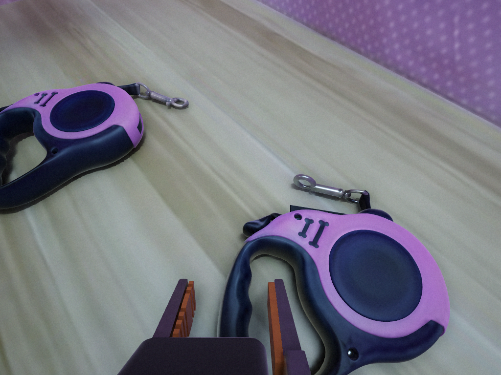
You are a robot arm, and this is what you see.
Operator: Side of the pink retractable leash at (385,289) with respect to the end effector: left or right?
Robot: right
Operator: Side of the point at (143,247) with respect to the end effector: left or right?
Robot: left
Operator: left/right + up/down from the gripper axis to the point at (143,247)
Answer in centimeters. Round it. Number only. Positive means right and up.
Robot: -6, -1
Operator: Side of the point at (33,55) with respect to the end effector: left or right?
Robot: left
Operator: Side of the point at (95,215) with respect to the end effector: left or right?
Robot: left
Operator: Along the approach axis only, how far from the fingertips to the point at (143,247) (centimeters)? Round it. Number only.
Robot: 5
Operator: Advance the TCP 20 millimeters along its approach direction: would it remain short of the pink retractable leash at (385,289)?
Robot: no
